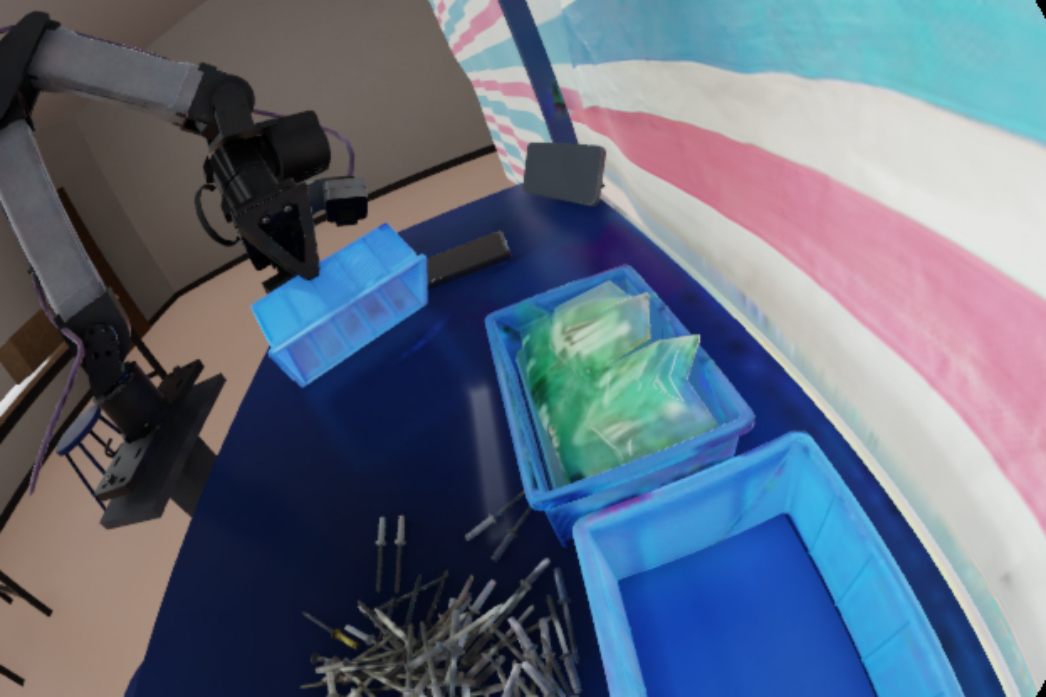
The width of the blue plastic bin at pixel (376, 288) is 5.5 inches.
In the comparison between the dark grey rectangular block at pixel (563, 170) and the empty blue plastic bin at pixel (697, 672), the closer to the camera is the empty blue plastic bin.
